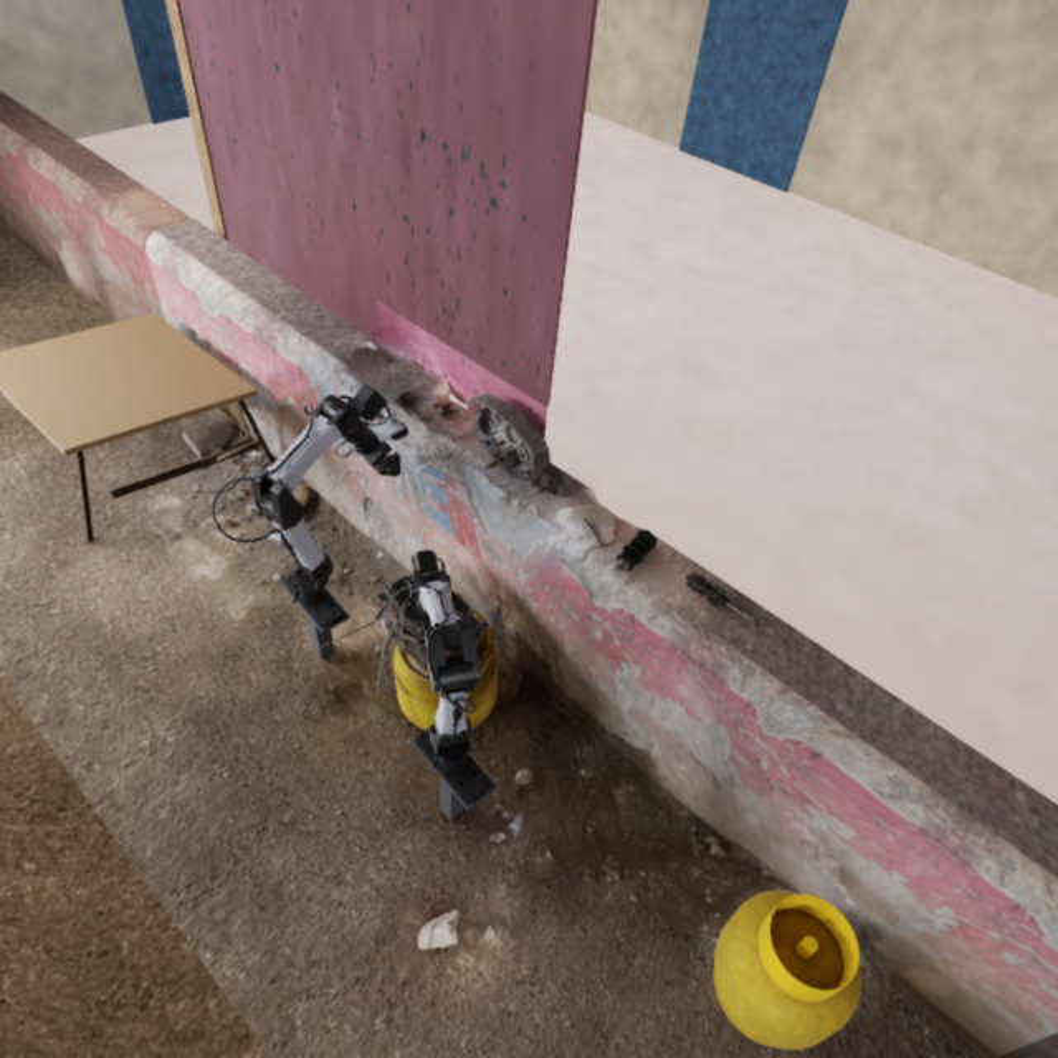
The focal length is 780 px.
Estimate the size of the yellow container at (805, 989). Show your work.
Real size ≈ 30.1 cm
Opposite edges: (714, 970), (859, 970)
Size in the image = 859 − 714 = 145 px
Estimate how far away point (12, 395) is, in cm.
234.9
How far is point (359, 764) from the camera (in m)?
2.01
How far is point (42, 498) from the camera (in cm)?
256.7
